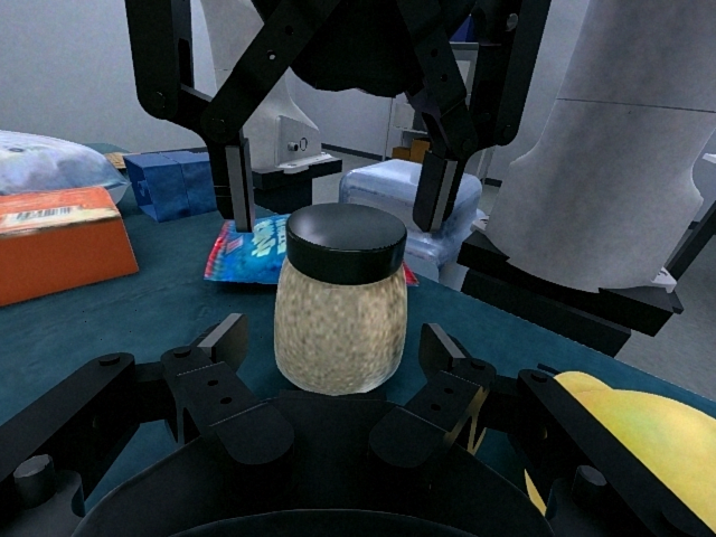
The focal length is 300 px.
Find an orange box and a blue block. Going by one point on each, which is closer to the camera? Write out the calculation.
Orange box: pixel (86, 238), depth ≈ 22.3 cm
Blue block: pixel (150, 179), depth ≈ 31.9 cm
Compare the depths: 22.3 < 31.9
Closer to the camera: orange box
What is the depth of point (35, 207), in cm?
23.0
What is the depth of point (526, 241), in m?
0.276
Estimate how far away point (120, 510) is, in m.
0.049
